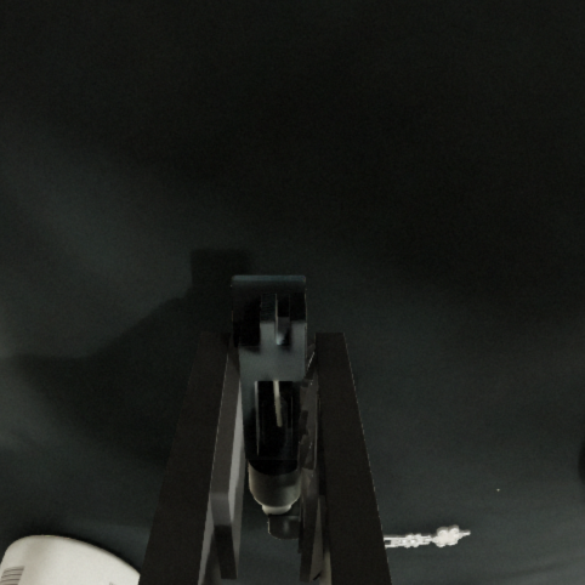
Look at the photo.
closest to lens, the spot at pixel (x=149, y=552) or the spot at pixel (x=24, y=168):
the spot at pixel (x=149, y=552)
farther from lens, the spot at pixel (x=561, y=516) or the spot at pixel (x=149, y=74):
the spot at pixel (x=561, y=516)
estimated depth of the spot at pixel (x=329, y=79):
0.14 m
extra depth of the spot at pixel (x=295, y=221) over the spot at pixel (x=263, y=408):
0.03 m
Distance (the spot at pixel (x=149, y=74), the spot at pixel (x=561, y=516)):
0.23 m
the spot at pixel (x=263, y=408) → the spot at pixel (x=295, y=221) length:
0.05 m
